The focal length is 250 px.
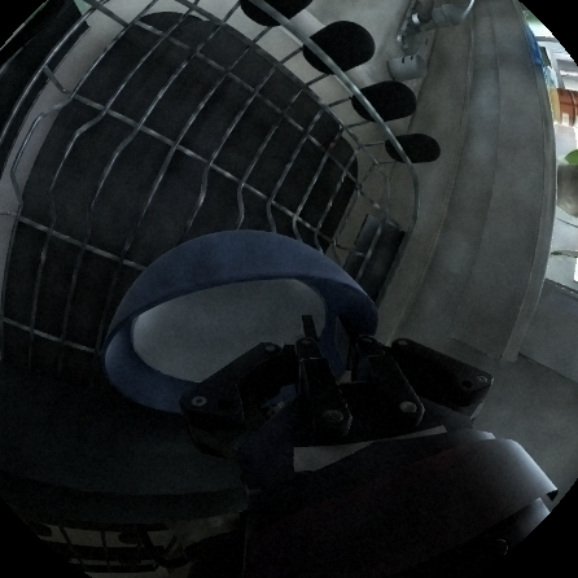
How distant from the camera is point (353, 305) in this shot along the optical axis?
160mm

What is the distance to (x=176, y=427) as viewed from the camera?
7.17 inches

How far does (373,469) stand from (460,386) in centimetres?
7.2

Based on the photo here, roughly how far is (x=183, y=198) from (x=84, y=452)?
21.0cm

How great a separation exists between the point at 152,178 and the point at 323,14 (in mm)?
621

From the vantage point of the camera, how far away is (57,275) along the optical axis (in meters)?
0.140

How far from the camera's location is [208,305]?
173mm

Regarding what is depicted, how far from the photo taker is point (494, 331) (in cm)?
21.8

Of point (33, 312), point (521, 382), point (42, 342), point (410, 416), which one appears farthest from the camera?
point (521, 382)

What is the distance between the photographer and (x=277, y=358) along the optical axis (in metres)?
0.114

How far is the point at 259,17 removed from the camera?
9.4 cm

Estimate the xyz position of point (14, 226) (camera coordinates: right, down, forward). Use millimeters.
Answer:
(-186, -38, 89)

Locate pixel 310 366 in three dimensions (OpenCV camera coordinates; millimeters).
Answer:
(9, 31, 96)

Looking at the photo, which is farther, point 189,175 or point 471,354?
point 471,354

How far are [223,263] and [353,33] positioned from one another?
0.550 ft

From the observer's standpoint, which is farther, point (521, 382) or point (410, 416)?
point (521, 382)

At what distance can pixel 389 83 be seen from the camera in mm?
128
